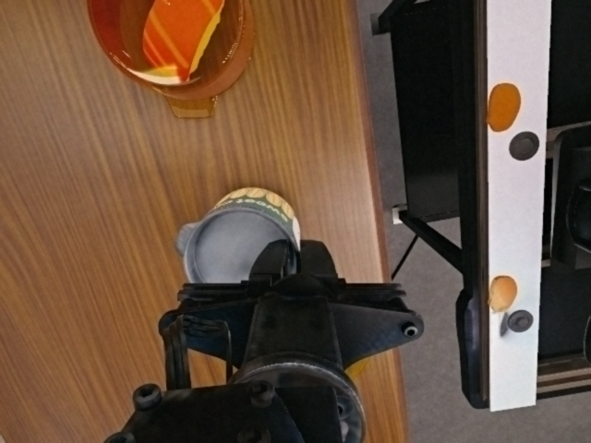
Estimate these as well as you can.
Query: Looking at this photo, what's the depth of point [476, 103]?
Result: 26.0cm
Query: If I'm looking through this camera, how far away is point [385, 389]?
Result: 28.7cm
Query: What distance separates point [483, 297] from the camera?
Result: 30.2cm
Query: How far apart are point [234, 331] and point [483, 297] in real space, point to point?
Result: 25.7cm
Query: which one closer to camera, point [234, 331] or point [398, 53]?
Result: Point [234, 331]
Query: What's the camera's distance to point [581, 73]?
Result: 25.8cm
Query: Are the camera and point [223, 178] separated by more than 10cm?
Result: Yes
